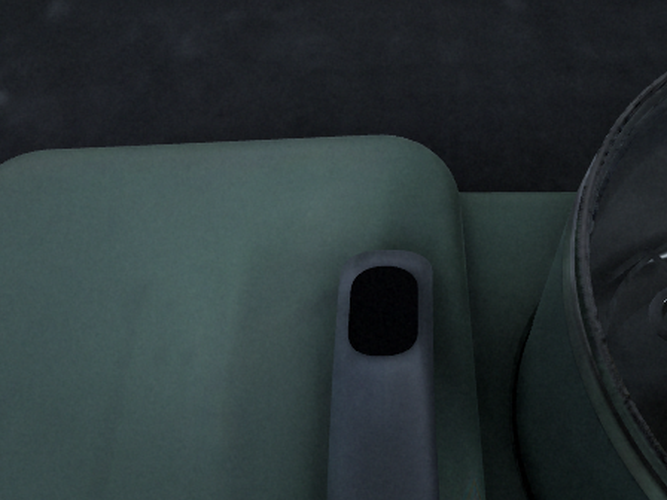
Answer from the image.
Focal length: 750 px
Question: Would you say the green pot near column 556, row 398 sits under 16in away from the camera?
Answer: Yes.

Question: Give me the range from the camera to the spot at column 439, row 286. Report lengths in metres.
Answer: 0.213m.

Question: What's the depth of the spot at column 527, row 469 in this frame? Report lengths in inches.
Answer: 8.8in.

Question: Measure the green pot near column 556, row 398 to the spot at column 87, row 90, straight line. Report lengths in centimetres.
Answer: 30.5cm.

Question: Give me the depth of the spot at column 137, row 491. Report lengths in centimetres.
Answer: 19.0cm.

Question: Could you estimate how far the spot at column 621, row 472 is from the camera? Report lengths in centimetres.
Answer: 15.0cm.

